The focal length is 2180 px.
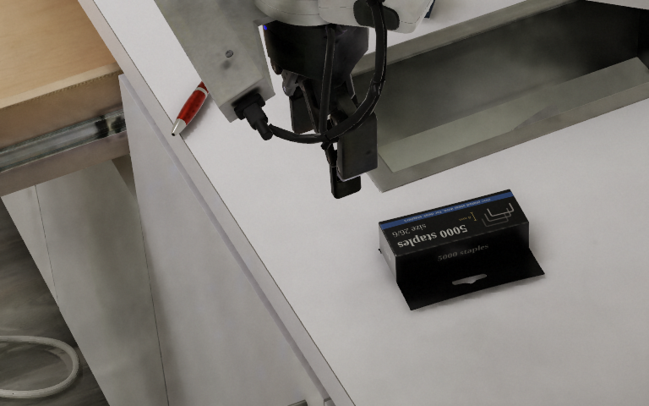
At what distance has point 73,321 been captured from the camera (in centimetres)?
267.6

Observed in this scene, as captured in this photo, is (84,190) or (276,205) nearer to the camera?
(276,205)

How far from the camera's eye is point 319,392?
5.488 ft

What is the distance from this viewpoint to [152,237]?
2062mm

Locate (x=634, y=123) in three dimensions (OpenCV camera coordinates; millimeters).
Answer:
(256, -66, 1803)

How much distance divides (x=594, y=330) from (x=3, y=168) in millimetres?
640

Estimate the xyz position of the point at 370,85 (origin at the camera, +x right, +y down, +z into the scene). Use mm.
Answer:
(29, -73, 1354)

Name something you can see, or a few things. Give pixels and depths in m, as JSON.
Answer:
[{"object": "red pen", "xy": [199, 92], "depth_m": 1.842}, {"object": "white cable", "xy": [36, 340], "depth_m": 2.854}, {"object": "black box", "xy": [411, 250], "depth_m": 1.665}]

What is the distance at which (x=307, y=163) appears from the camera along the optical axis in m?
1.788

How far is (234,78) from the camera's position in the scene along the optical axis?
4.728 ft

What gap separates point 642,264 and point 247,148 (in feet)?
1.134

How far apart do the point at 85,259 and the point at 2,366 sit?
0.440 meters

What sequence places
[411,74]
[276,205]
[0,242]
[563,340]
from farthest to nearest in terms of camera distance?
1. [0,242]
2. [411,74]
3. [276,205]
4. [563,340]

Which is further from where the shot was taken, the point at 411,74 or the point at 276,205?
the point at 411,74

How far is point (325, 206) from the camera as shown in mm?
1749

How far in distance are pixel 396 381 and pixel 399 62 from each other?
37.3 cm

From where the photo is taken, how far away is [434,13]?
1.925 meters

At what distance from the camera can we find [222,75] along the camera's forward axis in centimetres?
144.6
